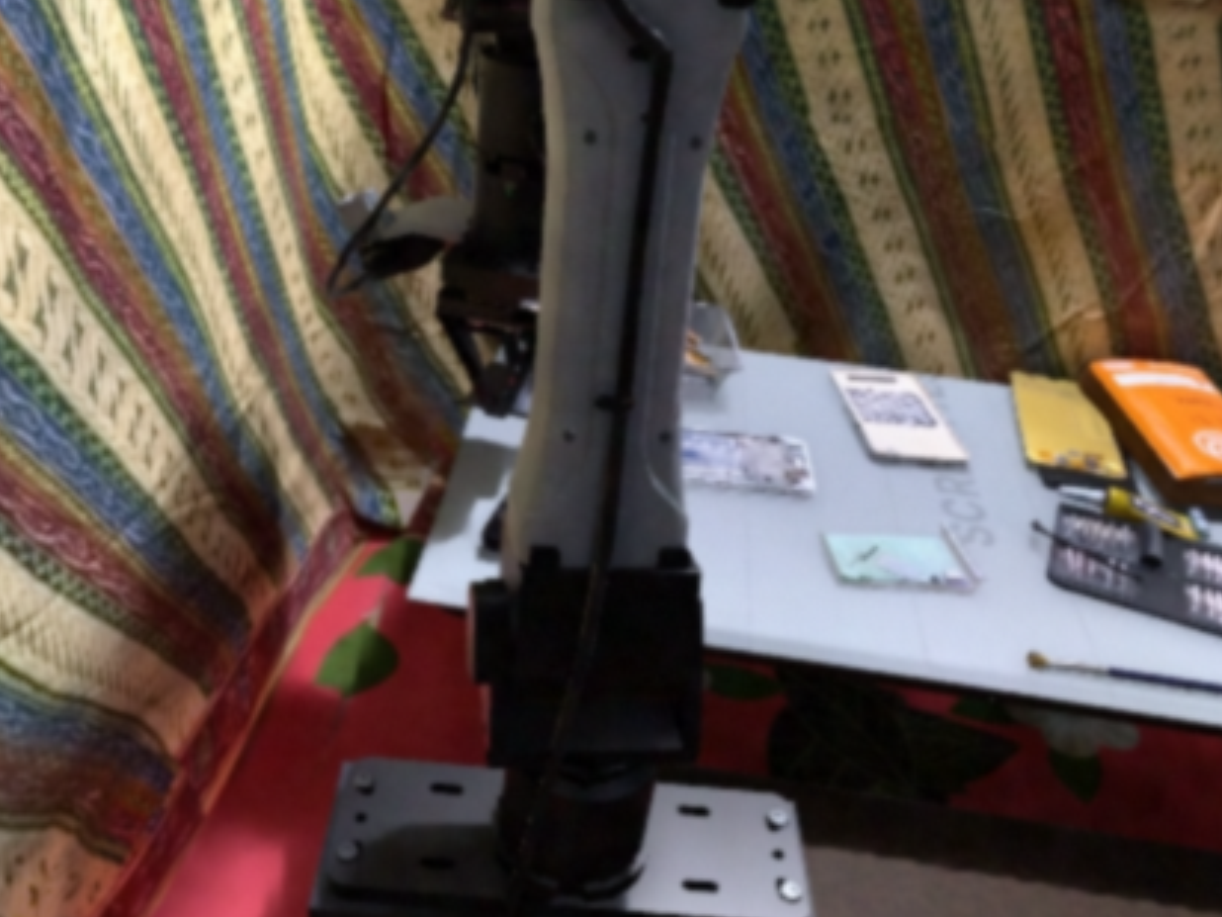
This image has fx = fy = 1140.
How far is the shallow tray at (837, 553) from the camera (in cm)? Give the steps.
Actual span ≈ 9.0 cm
Edge pixels: (827, 557), (972, 557)
Span in the image = 972 − 827 = 145 px
Depth = focal length × actual span ÷ span in the image = 1140 × 9.0 ÷ 145 = 70.8 cm
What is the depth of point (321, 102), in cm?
79.9
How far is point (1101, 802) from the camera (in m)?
0.82
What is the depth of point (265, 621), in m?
0.83
